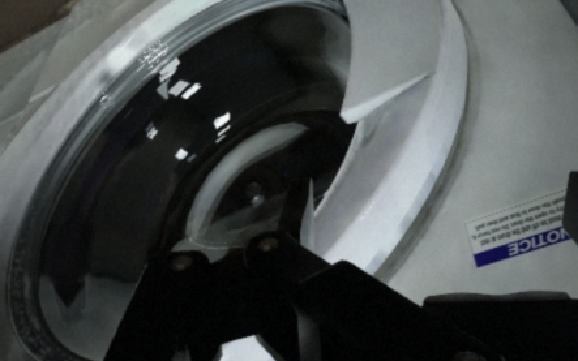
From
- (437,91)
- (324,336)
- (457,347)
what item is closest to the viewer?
(457,347)

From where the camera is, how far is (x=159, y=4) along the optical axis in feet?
1.919

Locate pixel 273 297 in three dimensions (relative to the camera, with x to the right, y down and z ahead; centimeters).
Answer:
(-0.3, 2.7, 11.6)

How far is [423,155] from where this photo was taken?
27.4 cm

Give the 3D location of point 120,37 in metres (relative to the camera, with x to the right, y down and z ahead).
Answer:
(-0.197, -0.173, 0.602)

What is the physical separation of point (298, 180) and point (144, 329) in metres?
0.071

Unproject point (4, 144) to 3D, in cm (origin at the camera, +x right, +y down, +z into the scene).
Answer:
(-33.3, -4.6, 63.0)

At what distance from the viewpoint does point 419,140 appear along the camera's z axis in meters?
0.270

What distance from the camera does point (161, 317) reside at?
0.313 ft

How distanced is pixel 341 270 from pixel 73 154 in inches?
22.04

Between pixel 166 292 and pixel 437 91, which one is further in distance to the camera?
pixel 437 91

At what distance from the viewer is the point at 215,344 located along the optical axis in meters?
0.116

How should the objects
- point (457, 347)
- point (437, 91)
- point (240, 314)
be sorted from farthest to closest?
point (437, 91) > point (240, 314) > point (457, 347)

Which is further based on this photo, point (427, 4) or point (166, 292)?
point (427, 4)

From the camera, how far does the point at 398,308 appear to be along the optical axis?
0.084 metres

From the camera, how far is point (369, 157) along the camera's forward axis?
0.282 m

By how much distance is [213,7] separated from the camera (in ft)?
1.861

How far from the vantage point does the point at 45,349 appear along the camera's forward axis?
42.1cm

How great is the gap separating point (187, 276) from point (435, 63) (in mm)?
228

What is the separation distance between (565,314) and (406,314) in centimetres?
3.3

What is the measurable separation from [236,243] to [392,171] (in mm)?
154

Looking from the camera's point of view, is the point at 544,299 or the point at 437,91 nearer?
the point at 544,299

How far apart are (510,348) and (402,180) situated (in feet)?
0.628
